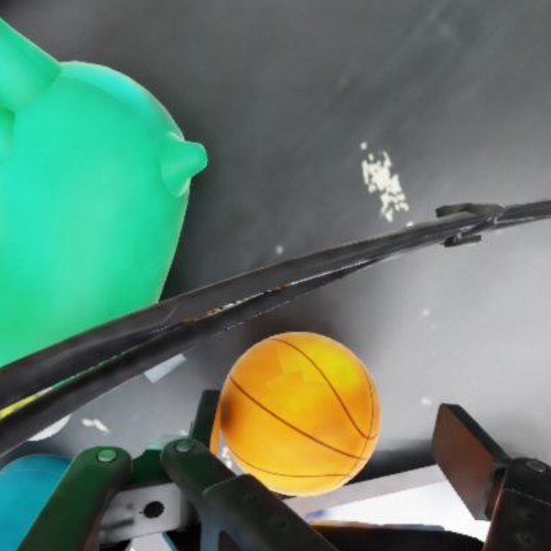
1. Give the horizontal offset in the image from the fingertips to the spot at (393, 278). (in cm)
Right by 3.3 cm.
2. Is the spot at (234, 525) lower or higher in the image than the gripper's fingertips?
Lower.
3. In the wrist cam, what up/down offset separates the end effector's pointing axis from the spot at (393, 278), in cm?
Up by 4.5 cm.
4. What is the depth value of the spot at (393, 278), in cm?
19.2 cm.
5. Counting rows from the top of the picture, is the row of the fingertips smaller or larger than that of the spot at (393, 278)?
Larger.
